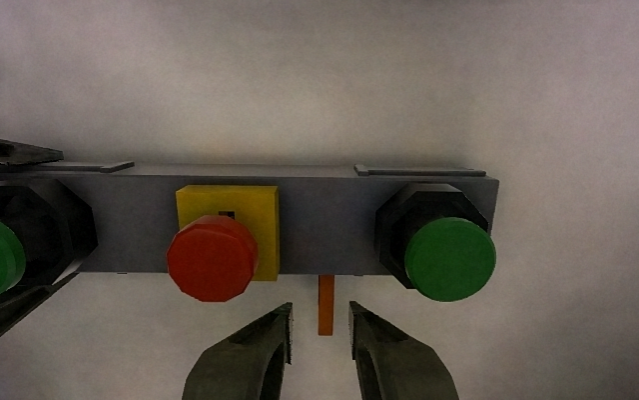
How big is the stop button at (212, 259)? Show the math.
Actual size ~ 3.1 cm
Opposite edges: (176, 284), (251, 234)
Apparent size = sqrt((251 - 176)**2 + (284 - 234)**2) = 90 px
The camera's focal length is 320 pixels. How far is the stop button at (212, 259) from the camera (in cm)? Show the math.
Depth = focal length * actual size / apparent size = 320 * 3.1 / 90 = 11.0 cm
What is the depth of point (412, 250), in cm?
11.2
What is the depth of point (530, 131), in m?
0.171
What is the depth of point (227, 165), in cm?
16.8
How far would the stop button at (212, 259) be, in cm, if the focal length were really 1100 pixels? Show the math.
Depth = focal length * actual size / apparent size = 1100 * 3.1 / 90 = 37.9 cm
